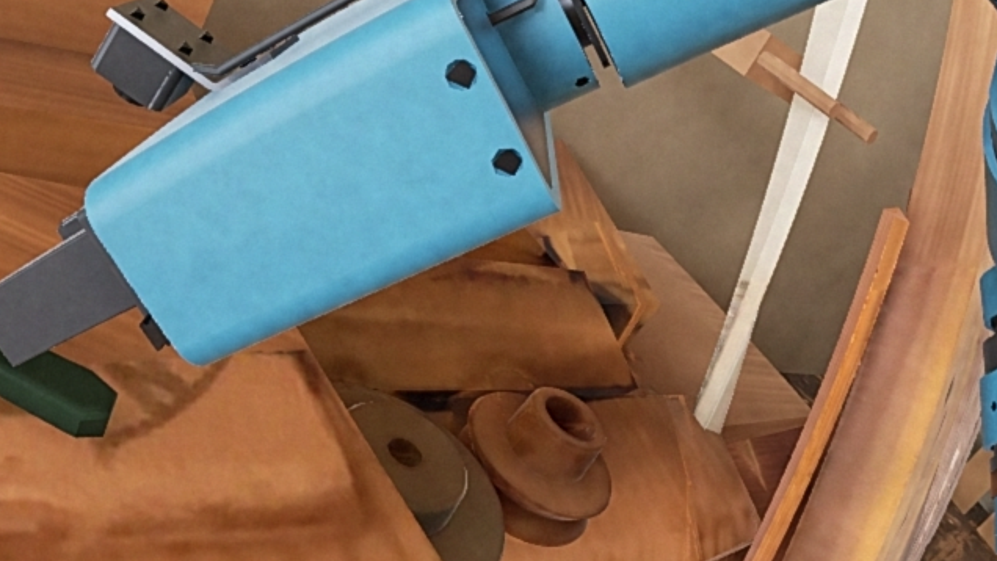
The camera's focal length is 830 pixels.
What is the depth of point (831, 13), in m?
0.72
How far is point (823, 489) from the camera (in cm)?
66.8
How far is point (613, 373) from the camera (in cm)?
75.3
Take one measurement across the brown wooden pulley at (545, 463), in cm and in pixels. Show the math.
Physical size ≈ 12.1 cm
Endpoints: (509, 391), (581, 534)
Size in pixels = √((581 − 509)² + (534 − 391)²) = 160 px
